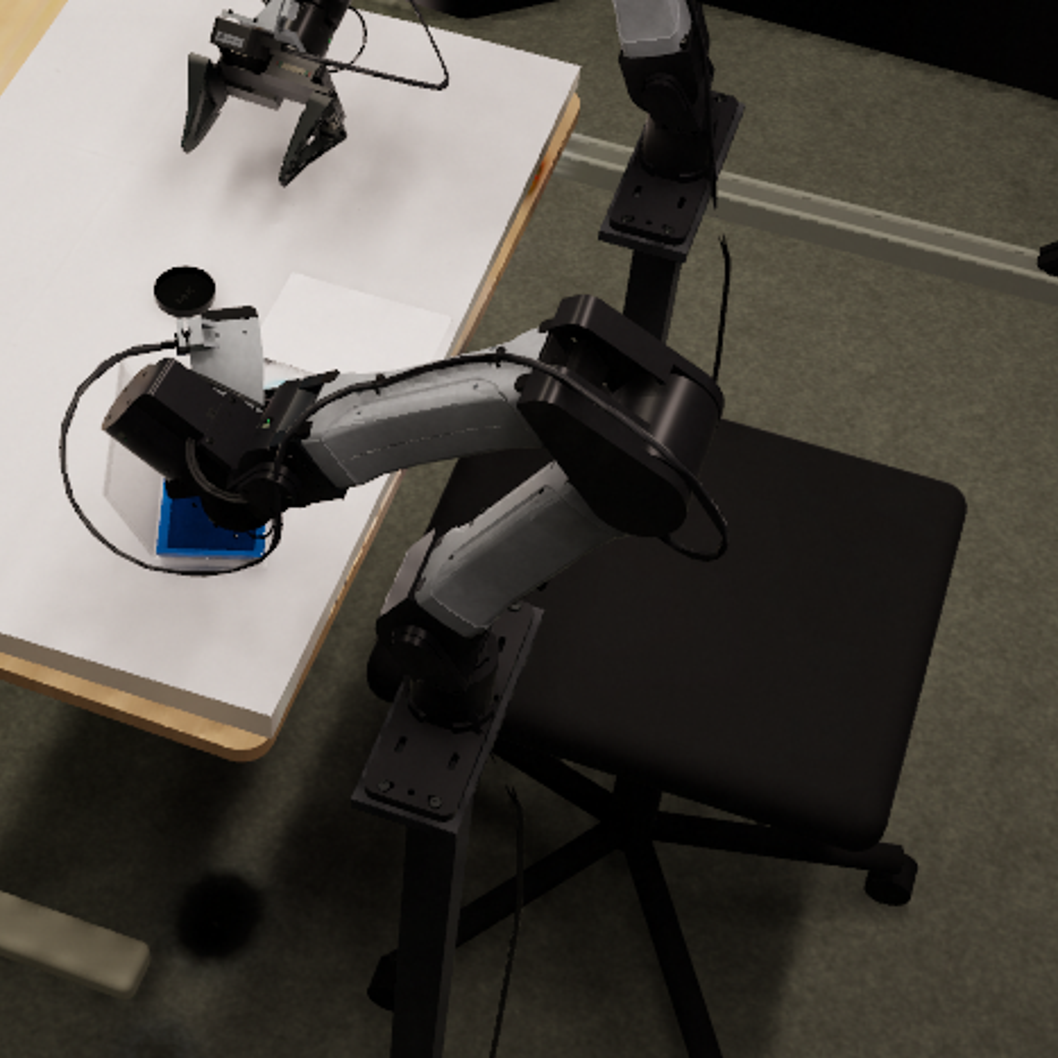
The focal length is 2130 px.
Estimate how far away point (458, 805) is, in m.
1.52
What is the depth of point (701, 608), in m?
1.87
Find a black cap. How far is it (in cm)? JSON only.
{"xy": [189, 295], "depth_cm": 183.4}
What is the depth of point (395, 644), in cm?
146.2
